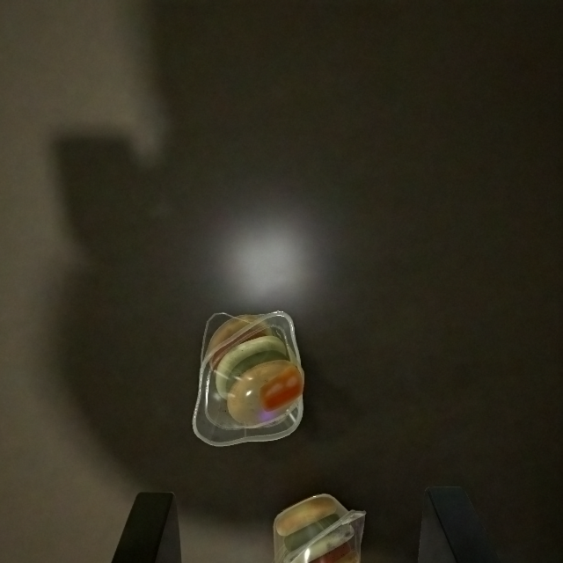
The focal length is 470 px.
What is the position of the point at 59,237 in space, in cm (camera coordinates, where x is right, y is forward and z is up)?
(-7.2, 15.3, 1.4)

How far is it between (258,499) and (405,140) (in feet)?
0.474

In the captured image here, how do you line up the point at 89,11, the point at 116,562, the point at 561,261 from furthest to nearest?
the point at 561,261
the point at 89,11
the point at 116,562

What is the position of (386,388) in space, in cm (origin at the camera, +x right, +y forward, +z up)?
(3.8, 17.2, -3.9)

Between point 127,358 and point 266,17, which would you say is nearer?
point 266,17

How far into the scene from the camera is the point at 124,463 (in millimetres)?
182

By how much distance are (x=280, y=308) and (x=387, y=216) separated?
4.7 cm

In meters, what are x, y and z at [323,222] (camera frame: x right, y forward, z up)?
(0.013, 0.151, 0.019)

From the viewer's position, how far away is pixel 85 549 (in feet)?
0.644

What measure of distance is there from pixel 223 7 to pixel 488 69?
7.8cm

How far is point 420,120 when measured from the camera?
141 millimetres

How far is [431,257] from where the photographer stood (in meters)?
0.155

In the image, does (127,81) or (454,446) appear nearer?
(127,81)

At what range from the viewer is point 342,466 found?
0.183 metres

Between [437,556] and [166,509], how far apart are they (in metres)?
0.050

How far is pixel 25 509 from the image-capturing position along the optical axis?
18.9 cm

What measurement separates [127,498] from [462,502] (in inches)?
5.70

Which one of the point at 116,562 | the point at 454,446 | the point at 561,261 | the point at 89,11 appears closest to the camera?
the point at 116,562

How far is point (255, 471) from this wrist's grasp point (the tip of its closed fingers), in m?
0.089

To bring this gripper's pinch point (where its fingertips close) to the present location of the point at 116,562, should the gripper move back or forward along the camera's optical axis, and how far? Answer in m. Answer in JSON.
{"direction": "back", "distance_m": 0.023}

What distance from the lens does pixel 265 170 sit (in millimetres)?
146

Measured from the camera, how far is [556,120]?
5.57 inches

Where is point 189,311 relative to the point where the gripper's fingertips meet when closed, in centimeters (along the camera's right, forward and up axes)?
(-3.5, 6.3, 3.9)

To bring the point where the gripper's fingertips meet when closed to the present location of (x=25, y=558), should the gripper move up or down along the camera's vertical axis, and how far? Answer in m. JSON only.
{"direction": "down", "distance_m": 0.066}

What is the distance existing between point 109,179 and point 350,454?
131 mm

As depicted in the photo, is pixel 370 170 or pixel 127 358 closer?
pixel 370 170

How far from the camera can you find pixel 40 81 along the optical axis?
5.41 inches
